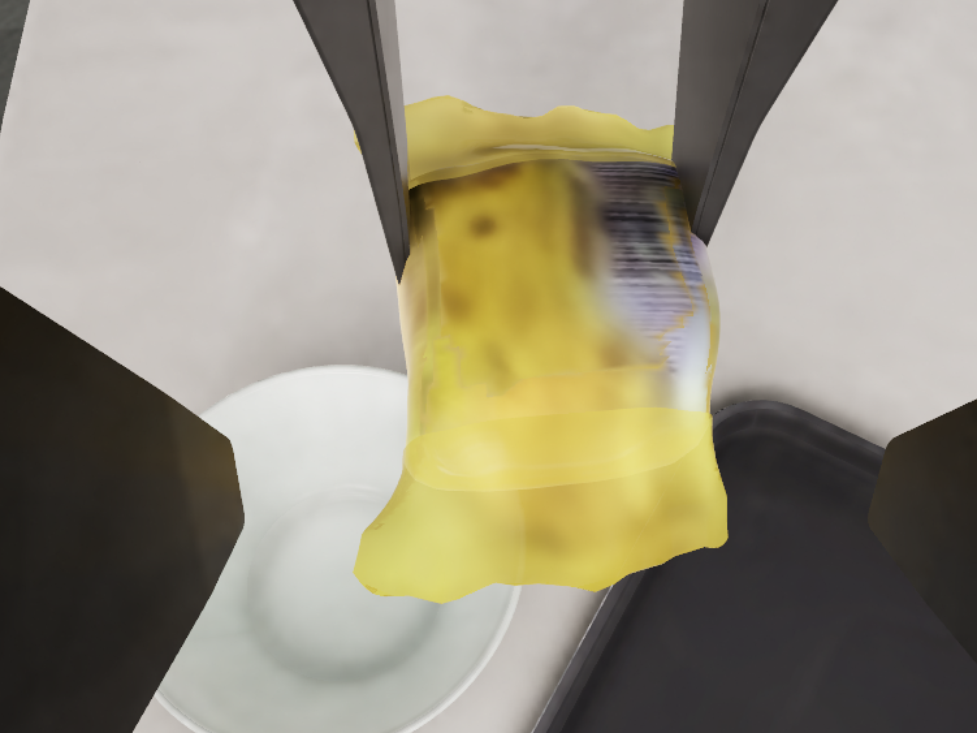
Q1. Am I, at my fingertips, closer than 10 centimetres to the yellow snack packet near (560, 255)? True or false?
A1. true

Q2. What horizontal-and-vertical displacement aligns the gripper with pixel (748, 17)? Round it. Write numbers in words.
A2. right by three centimetres, then up by five centimetres

